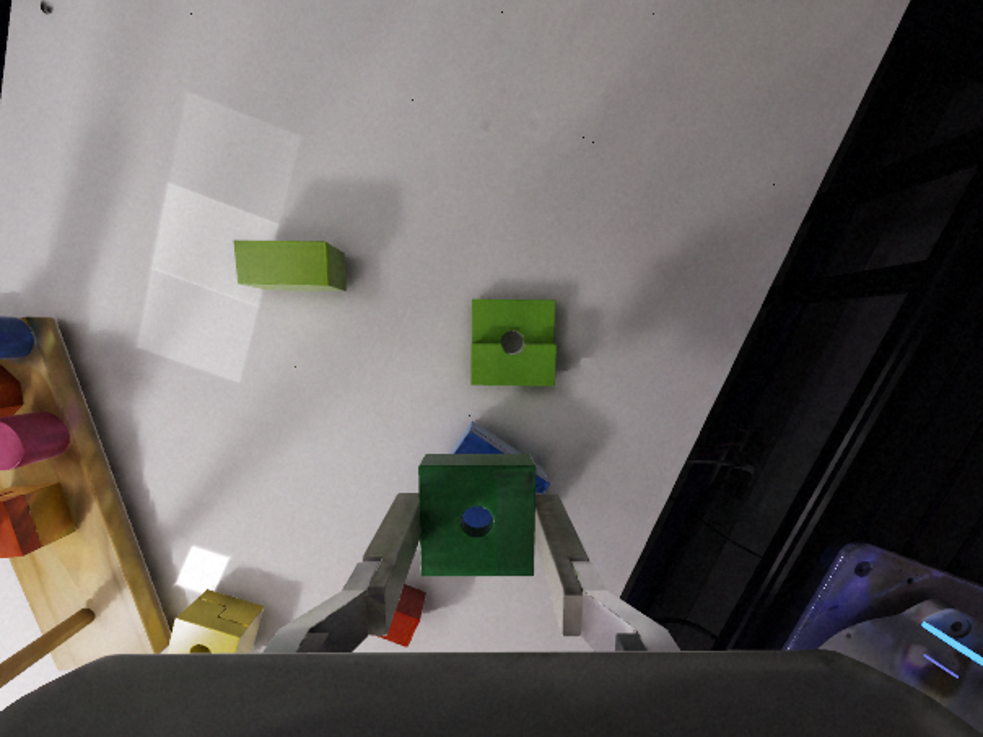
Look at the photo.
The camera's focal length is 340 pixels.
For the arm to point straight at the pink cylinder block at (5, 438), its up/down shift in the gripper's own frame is 3 cm up.
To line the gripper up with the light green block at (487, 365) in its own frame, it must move 8 cm up.
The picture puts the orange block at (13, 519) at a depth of 22 cm.
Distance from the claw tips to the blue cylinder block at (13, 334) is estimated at 33 cm.
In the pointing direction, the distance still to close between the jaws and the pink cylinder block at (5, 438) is 3 cm.
